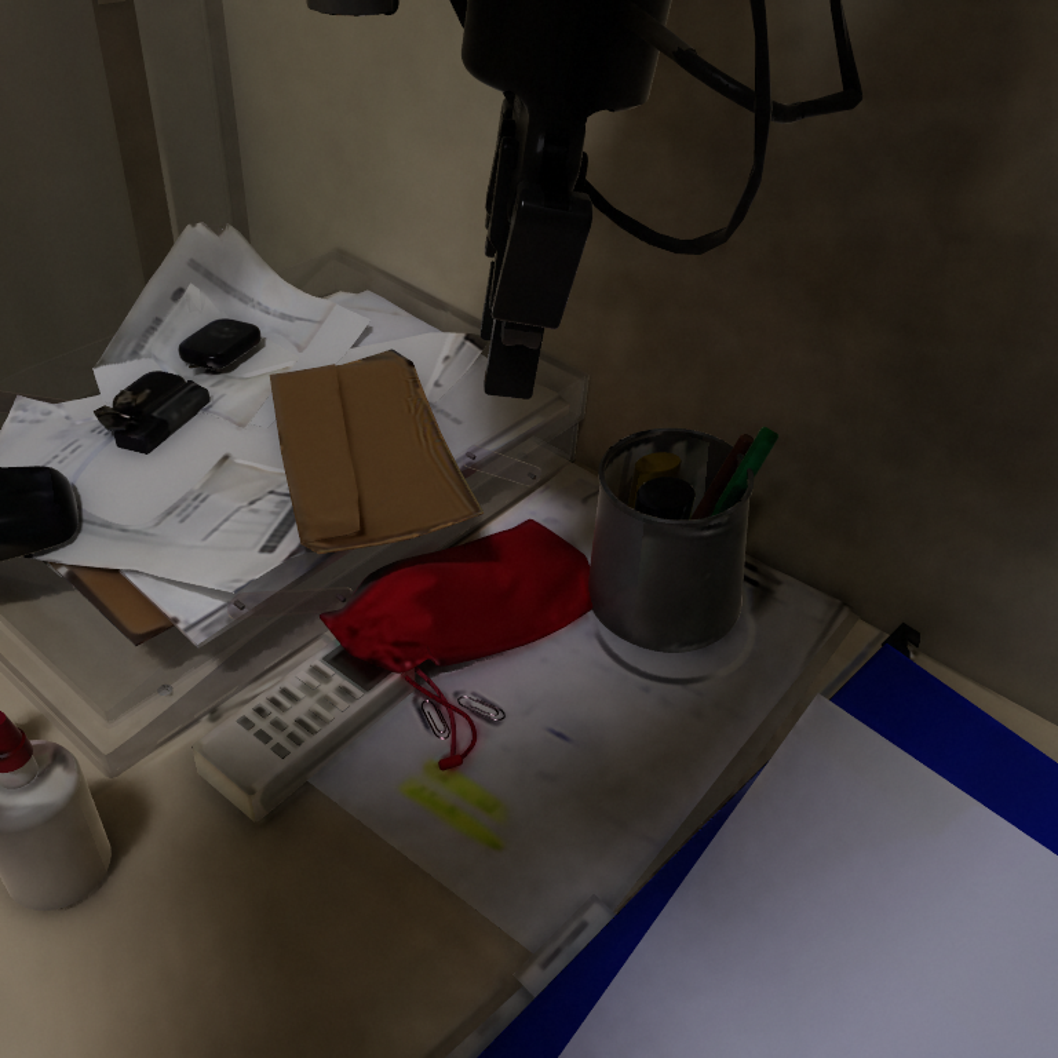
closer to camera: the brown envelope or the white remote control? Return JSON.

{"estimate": "white remote control"}

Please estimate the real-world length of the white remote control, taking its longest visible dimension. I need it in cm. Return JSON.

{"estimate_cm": 9.6}

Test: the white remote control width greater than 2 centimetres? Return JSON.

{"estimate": true}

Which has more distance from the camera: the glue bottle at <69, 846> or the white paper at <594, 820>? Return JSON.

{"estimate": "white paper"}

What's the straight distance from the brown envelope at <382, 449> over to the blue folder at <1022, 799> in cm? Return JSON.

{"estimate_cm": 38.6}

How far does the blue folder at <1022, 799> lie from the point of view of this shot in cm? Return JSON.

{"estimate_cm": 47.5}

